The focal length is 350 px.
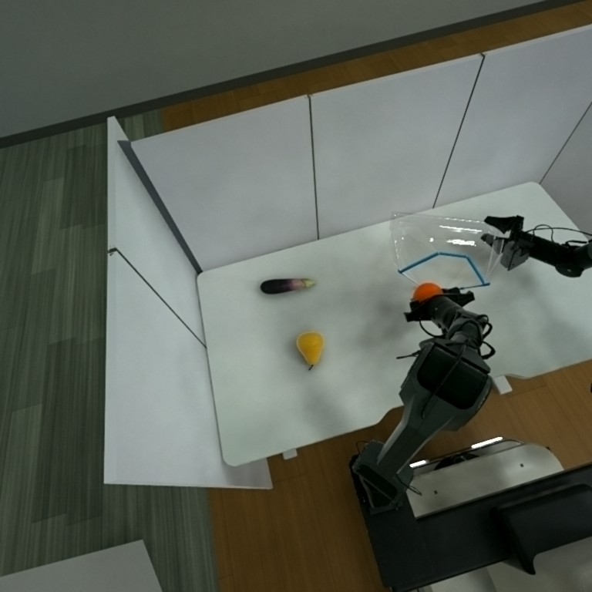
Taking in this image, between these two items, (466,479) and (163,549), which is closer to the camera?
(466,479)

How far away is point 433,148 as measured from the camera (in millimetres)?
973

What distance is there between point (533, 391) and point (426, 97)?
4.540 feet

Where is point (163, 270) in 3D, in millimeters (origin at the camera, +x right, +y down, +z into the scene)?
(-320, -63, 851)

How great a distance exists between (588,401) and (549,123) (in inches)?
47.91

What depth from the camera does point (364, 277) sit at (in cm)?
108.4

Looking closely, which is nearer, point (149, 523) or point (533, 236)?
point (533, 236)

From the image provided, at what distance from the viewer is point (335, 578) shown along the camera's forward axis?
4.338 feet

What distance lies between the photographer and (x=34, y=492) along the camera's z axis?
1.568m

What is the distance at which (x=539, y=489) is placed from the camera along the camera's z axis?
75.3cm

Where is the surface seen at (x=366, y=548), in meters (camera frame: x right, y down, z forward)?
(0.273, 0.976, 1.357)

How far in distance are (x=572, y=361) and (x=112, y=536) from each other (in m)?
1.780

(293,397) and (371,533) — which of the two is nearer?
(371,533)

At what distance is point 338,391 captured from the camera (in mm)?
925

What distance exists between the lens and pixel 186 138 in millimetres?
769

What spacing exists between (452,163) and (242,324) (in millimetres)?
784

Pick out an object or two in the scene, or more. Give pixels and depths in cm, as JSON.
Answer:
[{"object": "clear zip bag", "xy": [415, 250], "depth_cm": 92.6}, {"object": "dark purple eggplant", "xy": [286, 285], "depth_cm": 105.3}, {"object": "yellow pear", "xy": [311, 355], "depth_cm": 93.4}]

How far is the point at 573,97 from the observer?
952 millimetres
